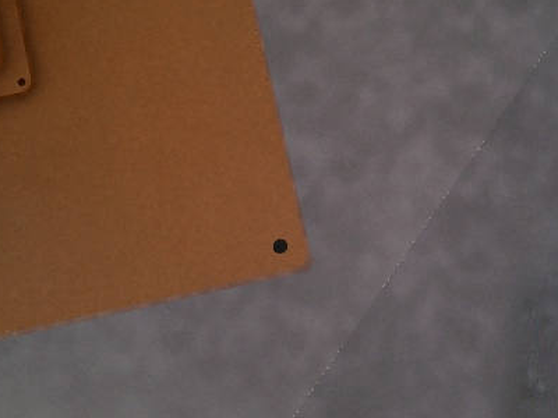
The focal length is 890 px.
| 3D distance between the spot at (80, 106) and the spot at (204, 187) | 12.6 cm |
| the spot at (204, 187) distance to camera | 74.6 cm |
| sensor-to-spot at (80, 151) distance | 75.4 cm |
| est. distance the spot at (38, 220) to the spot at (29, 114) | 9.0 cm |
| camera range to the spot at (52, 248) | 74.9 cm |
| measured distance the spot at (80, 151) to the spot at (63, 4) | 12.7 cm |
